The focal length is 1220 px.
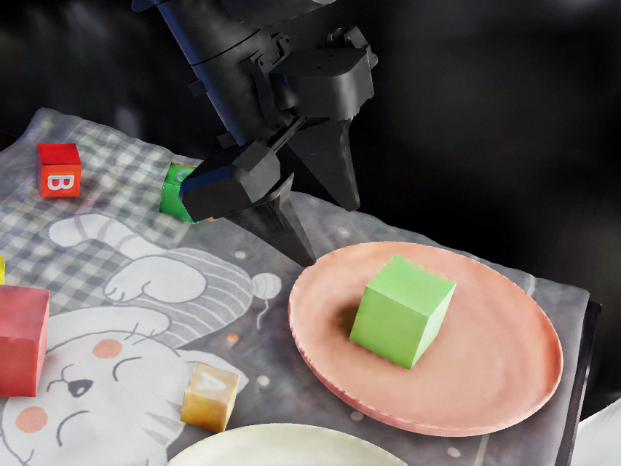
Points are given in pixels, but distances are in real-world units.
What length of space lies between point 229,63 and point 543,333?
0.303m

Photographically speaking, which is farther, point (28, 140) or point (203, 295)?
point (28, 140)

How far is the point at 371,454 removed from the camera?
76.0cm

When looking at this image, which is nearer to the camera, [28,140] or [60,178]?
[60,178]

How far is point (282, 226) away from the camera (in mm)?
822

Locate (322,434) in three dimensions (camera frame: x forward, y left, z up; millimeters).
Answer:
(763, -8, -126)

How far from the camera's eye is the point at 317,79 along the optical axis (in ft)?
2.574

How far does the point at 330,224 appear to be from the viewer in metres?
0.979

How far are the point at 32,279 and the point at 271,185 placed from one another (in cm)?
20.4

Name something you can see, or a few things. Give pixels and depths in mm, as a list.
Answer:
- green cube [394,306]: 838 mm
- small red block [54,178]: 940 mm
- small wooden block [207,399]: 764 mm
- red cube [12,340]: 746 mm

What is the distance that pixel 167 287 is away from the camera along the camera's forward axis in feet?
2.914

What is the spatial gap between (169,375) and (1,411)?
0.111 meters

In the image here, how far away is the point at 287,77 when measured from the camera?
79.4 cm

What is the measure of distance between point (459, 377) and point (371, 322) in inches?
2.91

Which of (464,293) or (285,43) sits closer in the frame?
(285,43)

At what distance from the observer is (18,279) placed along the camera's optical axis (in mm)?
865

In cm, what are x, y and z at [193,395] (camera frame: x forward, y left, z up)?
(76.5, 7.3, -10.2)

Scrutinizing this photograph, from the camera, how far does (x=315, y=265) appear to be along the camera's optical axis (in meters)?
0.899
